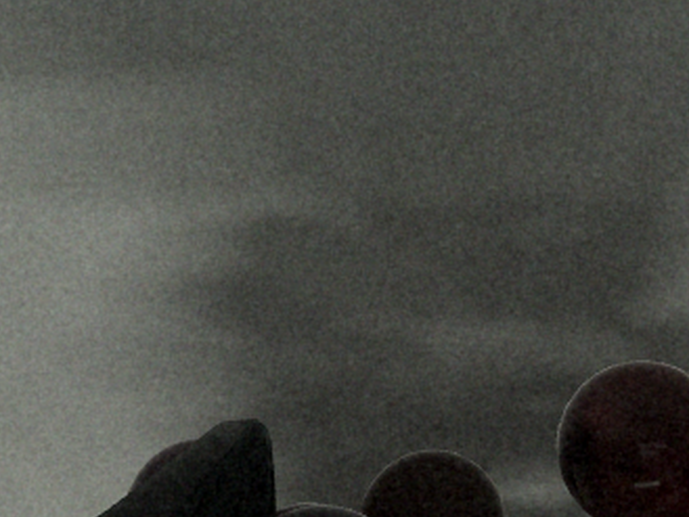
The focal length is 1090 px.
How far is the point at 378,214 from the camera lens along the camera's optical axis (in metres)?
0.18

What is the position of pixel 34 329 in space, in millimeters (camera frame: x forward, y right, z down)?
(214, -57, 14)

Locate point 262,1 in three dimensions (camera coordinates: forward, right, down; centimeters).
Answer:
(15.1, -1.0, -3.4)

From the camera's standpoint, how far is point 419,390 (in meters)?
0.21

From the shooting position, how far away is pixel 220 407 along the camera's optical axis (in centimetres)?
22.3

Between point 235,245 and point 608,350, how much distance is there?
2.64 inches

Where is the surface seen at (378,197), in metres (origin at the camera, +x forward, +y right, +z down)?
(0.173, 0.005, -0.009)

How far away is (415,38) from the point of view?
0.493 ft

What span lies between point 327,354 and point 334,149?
0.05 metres

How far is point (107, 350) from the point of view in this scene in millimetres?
215

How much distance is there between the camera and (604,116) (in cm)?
15.3

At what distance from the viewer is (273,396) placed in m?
0.22

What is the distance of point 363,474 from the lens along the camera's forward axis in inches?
9.16

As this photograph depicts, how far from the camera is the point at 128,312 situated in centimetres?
20.5
